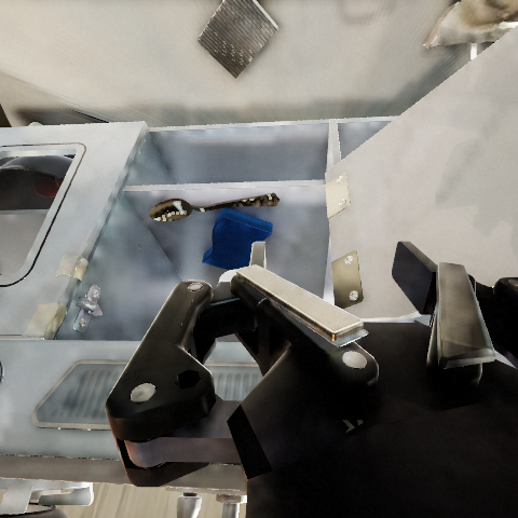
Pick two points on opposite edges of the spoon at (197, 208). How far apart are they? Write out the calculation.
True span ≈ 14.8 cm
Endpoints: (151, 211), (278, 203)
Span in the image = sqrt((278 - 151)^2 + (211 - 203)^2) = 127 px
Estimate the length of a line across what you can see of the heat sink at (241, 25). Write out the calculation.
True span ≈ 8.1 cm
Endpoints: (214, 58), (259, 4)
Span in the image = sqrt((259 - 214)^2 + (58 - 4)^2) = 70 px
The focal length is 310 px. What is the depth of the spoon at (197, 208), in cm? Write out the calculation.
Depth = focal length * true span / span in the image = 310 * 14.8 / 127 = 36.1 cm
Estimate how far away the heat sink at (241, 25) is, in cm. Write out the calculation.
Depth = focal length * true span / span in the image = 310 * 8.1 / 70 = 35.9 cm
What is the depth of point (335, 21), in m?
0.362
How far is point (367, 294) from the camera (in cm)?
22.0
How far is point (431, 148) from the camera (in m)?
0.230
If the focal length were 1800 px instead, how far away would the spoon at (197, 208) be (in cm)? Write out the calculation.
Depth = focal length * true span / span in the image = 1800 * 14.8 / 127 = 209.8 cm
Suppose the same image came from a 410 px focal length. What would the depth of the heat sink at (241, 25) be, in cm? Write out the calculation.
Depth = focal length * true span / span in the image = 410 * 8.1 / 70 = 47.4 cm
